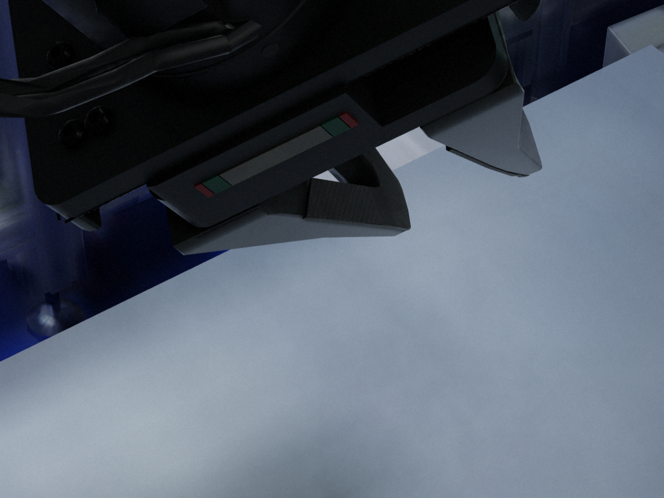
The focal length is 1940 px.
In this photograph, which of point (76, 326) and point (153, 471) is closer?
point (153, 471)

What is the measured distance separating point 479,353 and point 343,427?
0.045 metres

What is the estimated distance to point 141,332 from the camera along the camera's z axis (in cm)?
52.3

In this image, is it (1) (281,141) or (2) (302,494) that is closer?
(1) (281,141)

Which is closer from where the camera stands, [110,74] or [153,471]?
[110,74]

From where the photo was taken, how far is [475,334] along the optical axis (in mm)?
523

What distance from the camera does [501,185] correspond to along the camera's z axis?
22.28 inches

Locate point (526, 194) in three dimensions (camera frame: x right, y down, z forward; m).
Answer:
(0.056, -0.016, 0.563)

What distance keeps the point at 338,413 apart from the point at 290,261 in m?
0.058

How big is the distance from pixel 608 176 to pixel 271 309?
112 millimetres

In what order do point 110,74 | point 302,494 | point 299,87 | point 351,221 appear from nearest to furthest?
point 110,74, point 299,87, point 351,221, point 302,494

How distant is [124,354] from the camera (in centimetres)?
51.7

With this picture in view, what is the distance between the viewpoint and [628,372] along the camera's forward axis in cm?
51.3

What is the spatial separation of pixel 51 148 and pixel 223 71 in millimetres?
44

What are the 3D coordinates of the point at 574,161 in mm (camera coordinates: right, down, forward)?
(72, -26, 574)

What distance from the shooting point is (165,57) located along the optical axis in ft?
1.056

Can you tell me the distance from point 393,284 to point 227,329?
0.048 meters

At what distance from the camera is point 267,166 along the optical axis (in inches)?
14.25

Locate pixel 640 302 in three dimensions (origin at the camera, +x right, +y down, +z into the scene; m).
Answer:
(0.085, 0.015, 0.531)

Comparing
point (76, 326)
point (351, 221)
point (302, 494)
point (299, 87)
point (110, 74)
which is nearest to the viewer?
point (110, 74)

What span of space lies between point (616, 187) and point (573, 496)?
118mm

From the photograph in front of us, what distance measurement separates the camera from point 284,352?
0.518 metres

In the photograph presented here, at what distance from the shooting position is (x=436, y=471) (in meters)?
0.488
